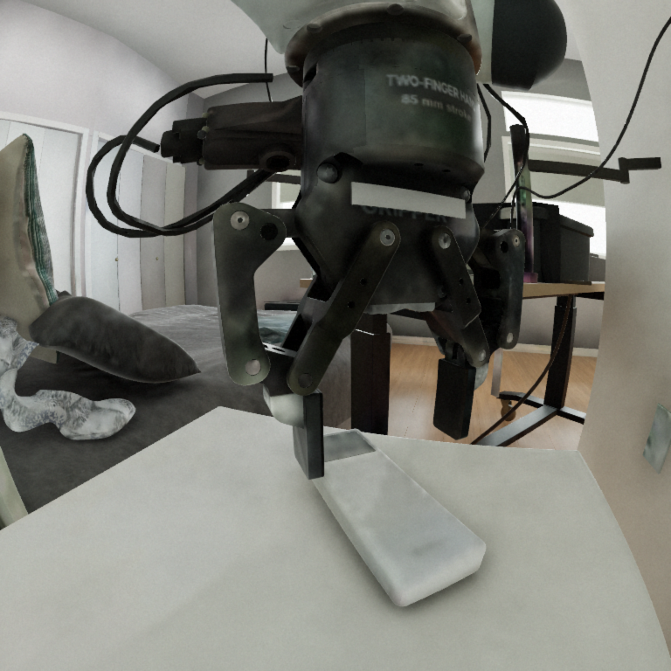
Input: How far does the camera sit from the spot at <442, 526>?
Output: 0.121m
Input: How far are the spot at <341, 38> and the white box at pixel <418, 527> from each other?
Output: 0.190m
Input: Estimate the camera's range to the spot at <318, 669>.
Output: 0.072m
